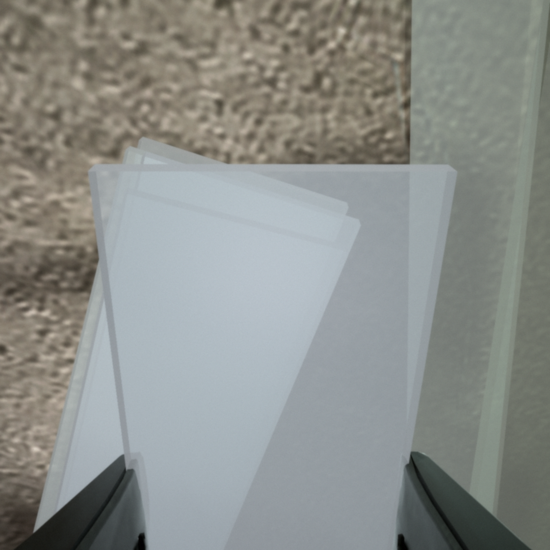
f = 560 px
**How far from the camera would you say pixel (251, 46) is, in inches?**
4

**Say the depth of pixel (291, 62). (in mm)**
104

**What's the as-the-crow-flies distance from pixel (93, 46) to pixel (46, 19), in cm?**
1

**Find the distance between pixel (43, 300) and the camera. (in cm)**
13

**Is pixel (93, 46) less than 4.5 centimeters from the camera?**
No.

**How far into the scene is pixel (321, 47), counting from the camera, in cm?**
10

